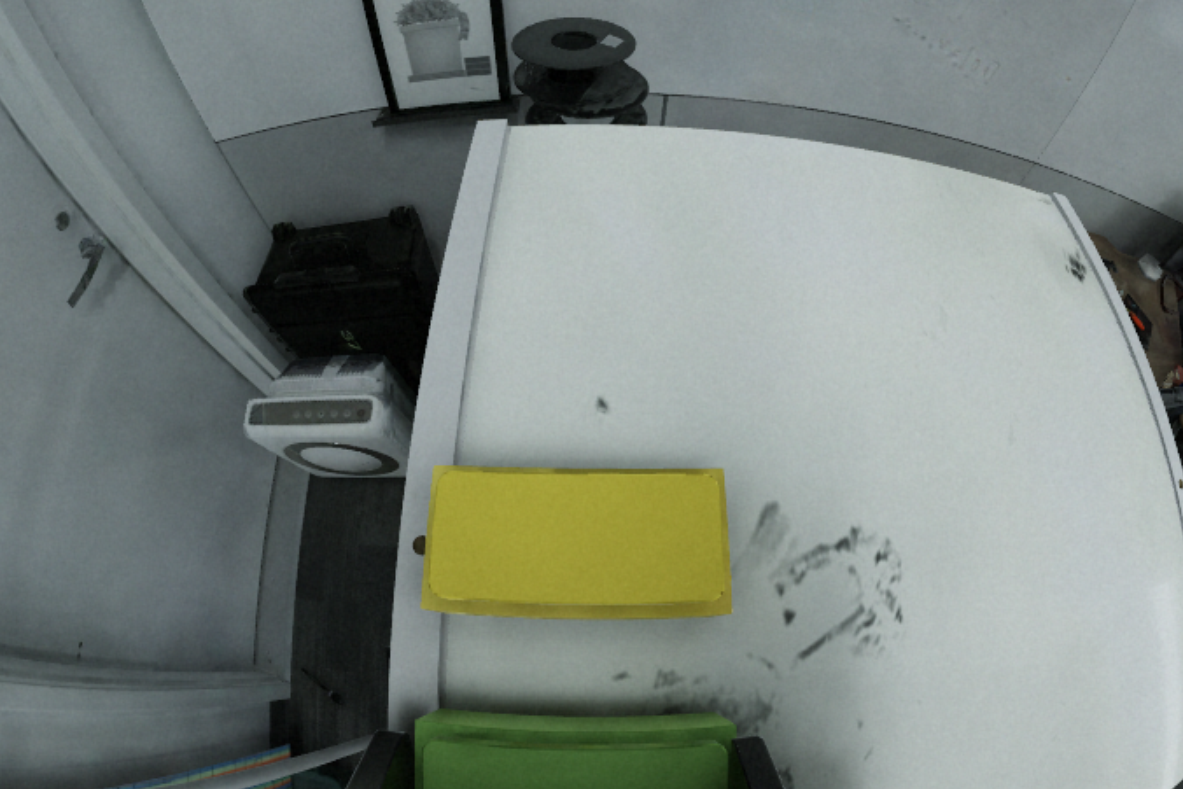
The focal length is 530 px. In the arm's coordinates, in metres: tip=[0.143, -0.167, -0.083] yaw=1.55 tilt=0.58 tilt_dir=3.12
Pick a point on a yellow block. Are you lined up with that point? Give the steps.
Yellow block: at (667, 557)
Going straight down, the gripper lands at: (570, 747)
Error right in the image ≈ 0.019 m
Error up in the image ≈ 0.043 m
Image right, in the arm's axes = (cos(yaw), sin(yaw)) = (cos(1.55), sin(1.55)) = (0.021, 1.000)
Image up, in the arm's axes = (-sin(yaw), cos(yaw)) = (-1.000, 0.021)
Move = error right · image right + error up · image up = 0.019 · (0.021, 1.000) + 0.043 · (-1.000, 0.021) = (-0.043, 0.020) m
Goal = tip + move = (0.143, -0.167) + (-0.043, 0.020) = (0.100, -0.147) m
Distance to move = √((-0.043)² + 0.020²) = 0.047 m
Lined up (within 0.02 m)? 0.047 ≥ 0.02, so no
